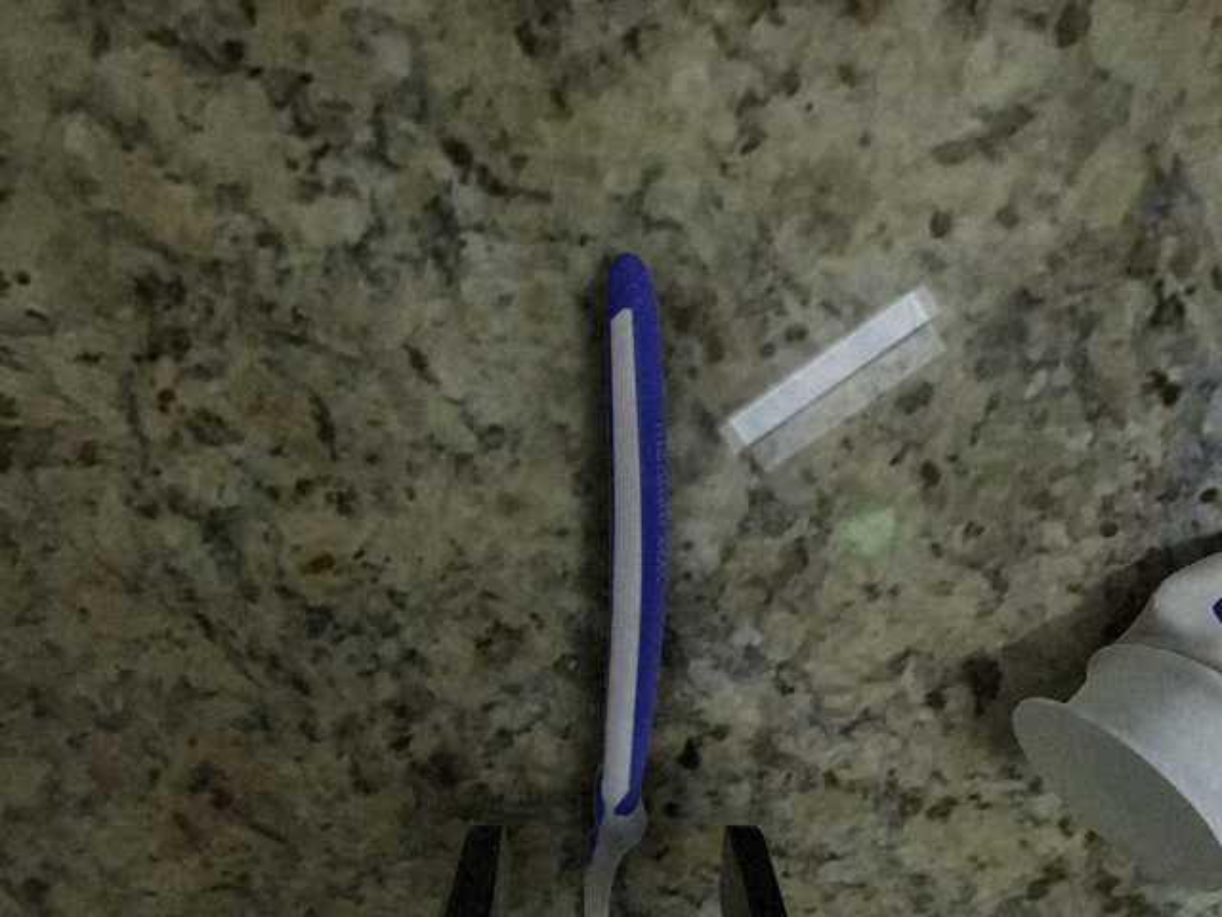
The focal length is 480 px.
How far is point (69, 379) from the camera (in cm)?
9.4
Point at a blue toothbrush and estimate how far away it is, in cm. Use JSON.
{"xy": [640, 341], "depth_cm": 8.1}
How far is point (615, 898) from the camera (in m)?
0.117
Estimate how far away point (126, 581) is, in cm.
10.2
